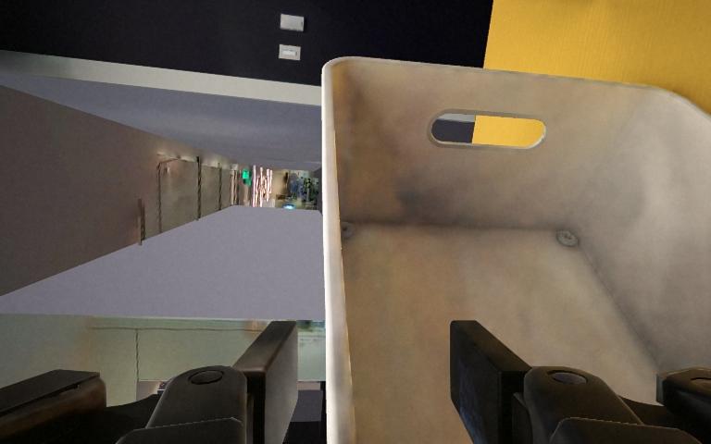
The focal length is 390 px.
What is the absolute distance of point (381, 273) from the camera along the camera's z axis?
34.0 centimetres

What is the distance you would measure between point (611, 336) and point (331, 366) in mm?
306

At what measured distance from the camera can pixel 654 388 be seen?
29.6 centimetres

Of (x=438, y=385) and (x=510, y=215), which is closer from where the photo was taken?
(x=438, y=385)

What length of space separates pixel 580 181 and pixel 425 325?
0.216m

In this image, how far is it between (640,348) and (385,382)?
0.220 meters

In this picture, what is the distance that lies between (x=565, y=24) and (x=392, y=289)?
1.280 ft

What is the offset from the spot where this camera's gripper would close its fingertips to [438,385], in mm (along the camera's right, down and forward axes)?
(53, 76, 164)

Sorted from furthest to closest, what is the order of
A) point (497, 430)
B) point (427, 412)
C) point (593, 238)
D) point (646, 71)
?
point (593, 238) > point (646, 71) > point (427, 412) > point (497, 430)

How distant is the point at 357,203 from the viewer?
376 mm

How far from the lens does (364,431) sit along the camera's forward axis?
0.250m

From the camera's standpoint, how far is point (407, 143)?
0.337 metres

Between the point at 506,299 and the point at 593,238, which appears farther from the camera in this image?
the point at 593,238

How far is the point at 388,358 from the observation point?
284 millimetres

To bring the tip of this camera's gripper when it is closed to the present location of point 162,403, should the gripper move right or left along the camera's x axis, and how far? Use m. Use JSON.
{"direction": "left", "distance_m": 0.030}

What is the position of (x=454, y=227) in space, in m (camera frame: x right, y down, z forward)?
(0.101, 0.005, 0.403)

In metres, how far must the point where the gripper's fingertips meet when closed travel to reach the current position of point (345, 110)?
0.241

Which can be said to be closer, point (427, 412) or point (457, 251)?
point (427, 412)

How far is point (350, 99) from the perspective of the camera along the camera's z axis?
30.7 centimetres

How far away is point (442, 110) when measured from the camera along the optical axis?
320 mm

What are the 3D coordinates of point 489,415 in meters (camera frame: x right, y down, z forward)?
(0.025, 0.036, 0.074)

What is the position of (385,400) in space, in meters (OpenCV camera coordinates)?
(0.020, 0.119, 0.263)

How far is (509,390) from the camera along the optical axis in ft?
0.224

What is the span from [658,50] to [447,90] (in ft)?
0.655

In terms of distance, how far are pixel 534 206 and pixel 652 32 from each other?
0.180m

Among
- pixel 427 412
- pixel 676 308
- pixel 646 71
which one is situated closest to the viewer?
pixel 427 412

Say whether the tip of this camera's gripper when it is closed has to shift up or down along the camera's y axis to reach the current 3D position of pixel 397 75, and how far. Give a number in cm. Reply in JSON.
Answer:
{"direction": "up", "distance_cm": 14.8}
